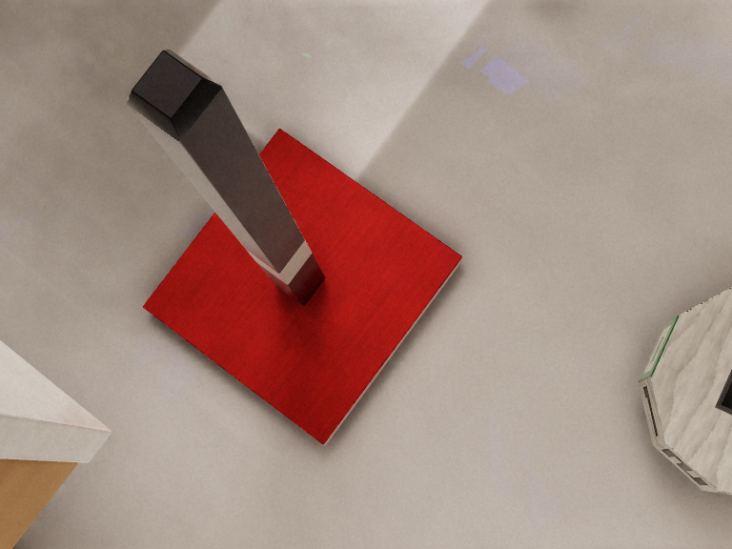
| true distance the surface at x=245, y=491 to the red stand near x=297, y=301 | 2.5 in. |
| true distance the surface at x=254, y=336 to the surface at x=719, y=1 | 7.6 in. |
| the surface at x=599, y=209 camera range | 14.8 in. |
